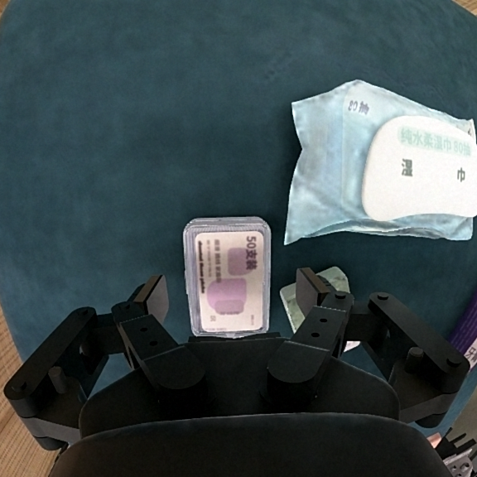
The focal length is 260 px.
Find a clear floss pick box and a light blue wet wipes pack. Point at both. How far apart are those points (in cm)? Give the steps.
Clear floss pick box: pixel (211, 264), depth: about 17.0 cm
Light blue wet wipes pack: pixel (363, 184), depth: about 13.6 cm
Gap in the image plane: about 10.1 cm
Depth gap = 17.0 - 13.6 = 3.4 cm
Total distance = sqrt(gap in the image plane^2 + depth gap^2) = sqrt(10.1^2 + 3.4^2) = 10.7 cm
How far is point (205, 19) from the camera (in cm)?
15.2
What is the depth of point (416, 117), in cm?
12.7
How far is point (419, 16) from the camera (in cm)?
15.2
